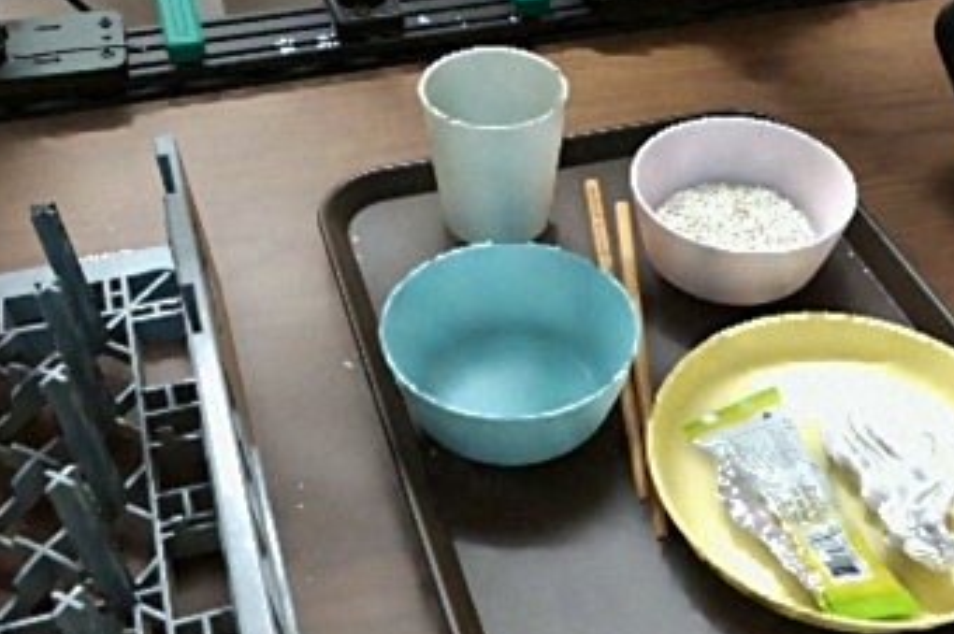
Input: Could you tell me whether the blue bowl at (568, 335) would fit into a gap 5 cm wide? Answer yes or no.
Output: no
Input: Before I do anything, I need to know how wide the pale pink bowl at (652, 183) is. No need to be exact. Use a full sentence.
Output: In reality, the pale pink bowl at (652, 183) is 11 cm wide.
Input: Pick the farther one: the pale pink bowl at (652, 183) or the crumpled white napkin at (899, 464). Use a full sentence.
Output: From the camera's viewpoint, the farther of the pale pink bowl at (652, 183) and the crumpled white napkin at (899, 464) is the pale pink bowl.
